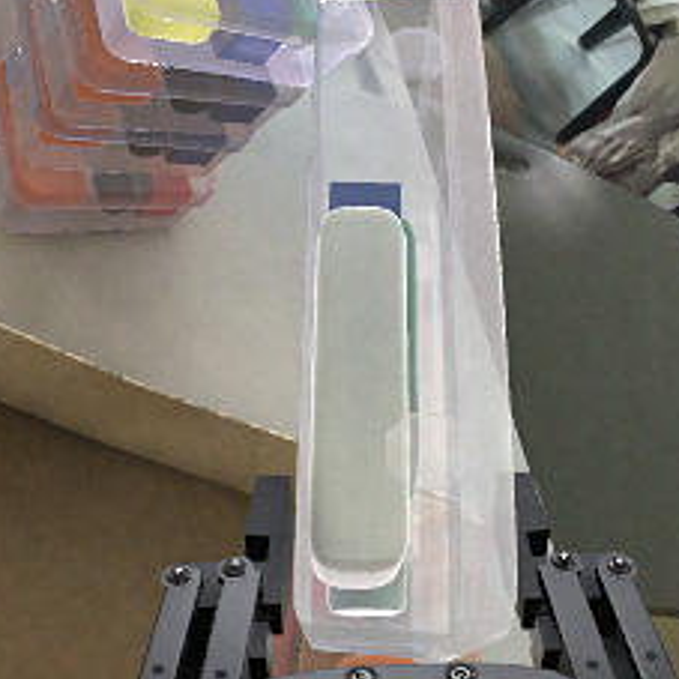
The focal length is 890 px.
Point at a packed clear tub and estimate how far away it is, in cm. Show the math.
Pixel: (411, 372)
Edge pixels: (302, 323), (505, 323)
Apparent span = 505 - 302 = 203 px
Real span ≈ 4.0 cm
Distance = focal length · real span / apparent span = 890 · 4.0 / 203 = 17.5 cm
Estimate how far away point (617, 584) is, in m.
0.150
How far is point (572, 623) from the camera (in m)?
0.142
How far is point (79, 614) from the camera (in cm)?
33.3
